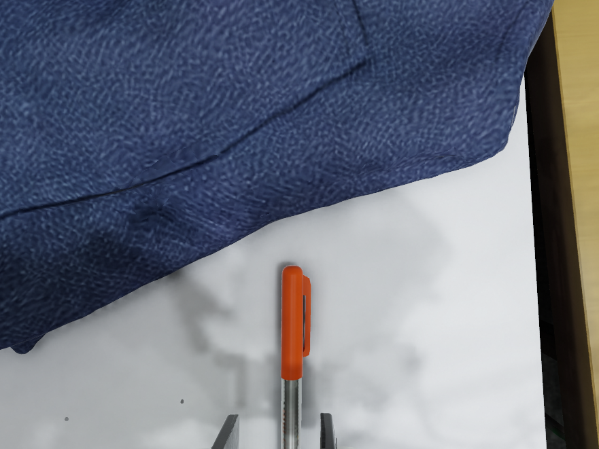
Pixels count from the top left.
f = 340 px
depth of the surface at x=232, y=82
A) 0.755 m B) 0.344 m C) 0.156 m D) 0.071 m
C
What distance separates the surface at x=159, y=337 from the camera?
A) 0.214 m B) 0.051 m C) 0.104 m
A
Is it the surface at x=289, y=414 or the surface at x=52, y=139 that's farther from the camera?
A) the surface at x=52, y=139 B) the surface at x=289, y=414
B
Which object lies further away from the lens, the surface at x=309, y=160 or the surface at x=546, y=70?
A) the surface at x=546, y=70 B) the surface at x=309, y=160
A
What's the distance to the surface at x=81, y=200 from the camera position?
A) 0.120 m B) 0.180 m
B
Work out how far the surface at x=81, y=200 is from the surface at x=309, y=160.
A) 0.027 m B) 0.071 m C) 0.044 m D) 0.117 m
D
